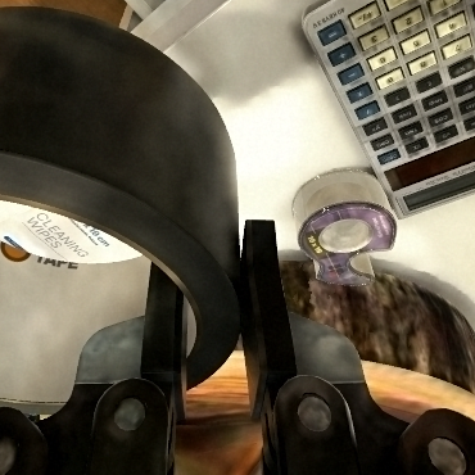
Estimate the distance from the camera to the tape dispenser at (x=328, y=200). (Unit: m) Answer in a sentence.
That's 0.223 metres.
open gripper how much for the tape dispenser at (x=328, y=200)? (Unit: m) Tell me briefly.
Maybe 0.050 metres.
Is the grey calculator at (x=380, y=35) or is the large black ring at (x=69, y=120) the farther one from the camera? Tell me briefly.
The grey calculator, I'd say.
